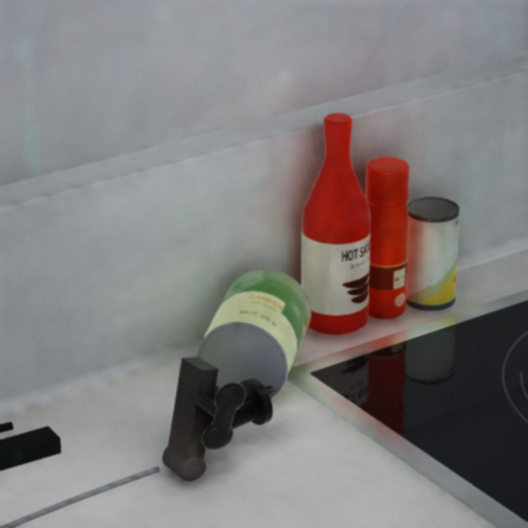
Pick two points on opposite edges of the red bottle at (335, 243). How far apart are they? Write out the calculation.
Physical span ≈ 11.0 cm
Endpoints: (333, 335), (339, 113)
Span in the image = √((339 - 333)² + (335 - 113)²) = 222 px
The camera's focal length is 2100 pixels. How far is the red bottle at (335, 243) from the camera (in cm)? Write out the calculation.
Distance from the camera = focal length · physical span / span in the image = 2100 · 11.0 / 222 = 104.1 cm
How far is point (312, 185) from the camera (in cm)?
101.5
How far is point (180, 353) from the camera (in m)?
1.002
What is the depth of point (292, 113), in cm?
101.5
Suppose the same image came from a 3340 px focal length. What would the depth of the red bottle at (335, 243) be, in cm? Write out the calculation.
Distance from the camera = focal length · physical span / span in the image = 3340 · 11.0 / 222 = 165.5 cm
